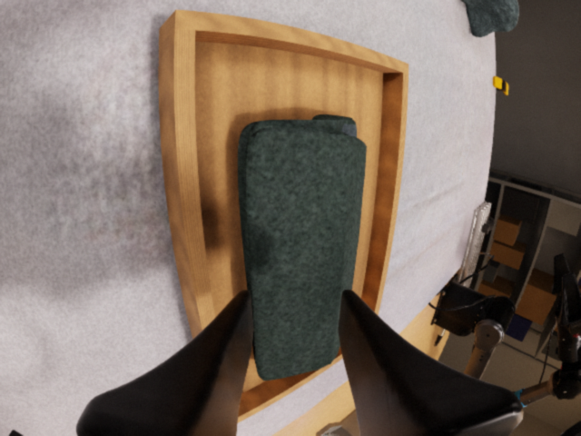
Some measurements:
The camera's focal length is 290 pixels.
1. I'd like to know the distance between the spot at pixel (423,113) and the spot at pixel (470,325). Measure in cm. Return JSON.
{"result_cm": 42.3}
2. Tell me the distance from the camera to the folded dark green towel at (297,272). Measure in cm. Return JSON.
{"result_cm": 14.3}
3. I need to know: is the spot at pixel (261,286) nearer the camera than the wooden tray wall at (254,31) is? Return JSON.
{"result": false}
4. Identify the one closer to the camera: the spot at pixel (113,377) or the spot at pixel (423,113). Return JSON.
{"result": "spot at pixel (113,377)"}
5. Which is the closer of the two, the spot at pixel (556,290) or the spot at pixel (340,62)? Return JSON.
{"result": "spot at pixel (340,62)"}
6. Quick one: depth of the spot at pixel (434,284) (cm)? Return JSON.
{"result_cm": 42.9}
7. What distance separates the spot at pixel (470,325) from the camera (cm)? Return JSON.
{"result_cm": 45.2}
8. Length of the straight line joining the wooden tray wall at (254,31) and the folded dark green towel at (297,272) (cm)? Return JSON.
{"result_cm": 11.4}
